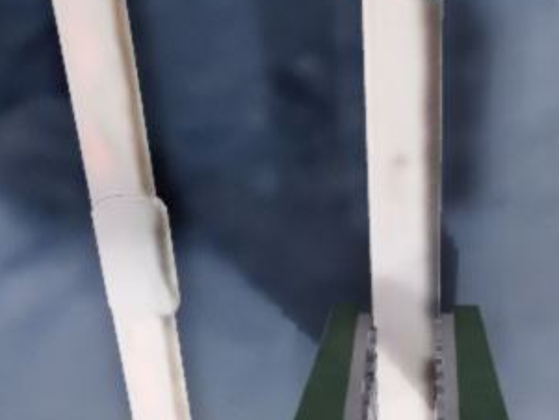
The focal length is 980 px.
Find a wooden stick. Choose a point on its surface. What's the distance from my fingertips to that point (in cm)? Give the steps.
Where the fingertips would meet: pixel (406, 373), depth ≈ 17.2 cm
Wooden stick: pixel (123, 227), depth ≈ 17.4 cm
Ahead = object depth - fingertip depth = 17.4 - 17.2 = 0.2 cm
Right of the fingertips ≈ -5.0 cm
Down from the fingertips ≈ -2.5 cm
Distance = √(ahead² + right² + down²) = √(0.2² + (-5.0)² + (-2.5)²) = 5.6 cm
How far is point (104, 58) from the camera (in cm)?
15.8
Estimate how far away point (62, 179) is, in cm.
17.3
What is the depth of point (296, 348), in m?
0.19
